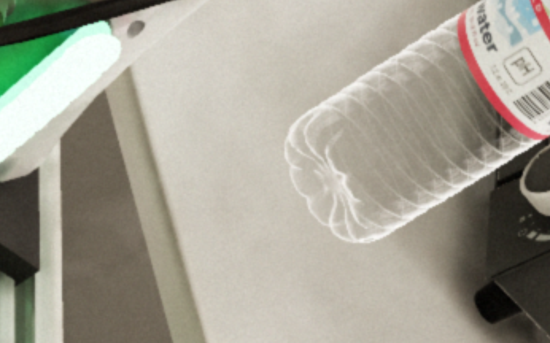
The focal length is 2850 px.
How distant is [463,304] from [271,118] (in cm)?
13.1

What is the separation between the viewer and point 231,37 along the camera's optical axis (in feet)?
4.069

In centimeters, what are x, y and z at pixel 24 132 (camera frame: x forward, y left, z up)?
(89.1, 7.8, 1.2)

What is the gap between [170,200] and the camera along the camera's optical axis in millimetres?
1122

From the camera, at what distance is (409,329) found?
1.229 m

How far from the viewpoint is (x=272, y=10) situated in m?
1.288

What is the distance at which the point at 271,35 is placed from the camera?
50.10 inches

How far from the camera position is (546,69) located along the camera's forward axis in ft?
3.780

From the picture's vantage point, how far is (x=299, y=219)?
120.1cm

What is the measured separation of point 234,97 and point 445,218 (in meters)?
0.152

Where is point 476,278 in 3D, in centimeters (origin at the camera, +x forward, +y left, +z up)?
(131.0, -9.2, -4.9)

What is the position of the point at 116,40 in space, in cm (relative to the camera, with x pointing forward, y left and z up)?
(86.8, 4.8, 4.0)

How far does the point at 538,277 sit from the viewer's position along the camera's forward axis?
1260mm

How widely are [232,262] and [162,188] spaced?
42 millimetres

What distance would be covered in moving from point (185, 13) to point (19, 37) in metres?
0.074

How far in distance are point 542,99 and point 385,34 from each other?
22.4cm

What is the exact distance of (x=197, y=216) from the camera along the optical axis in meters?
1.133
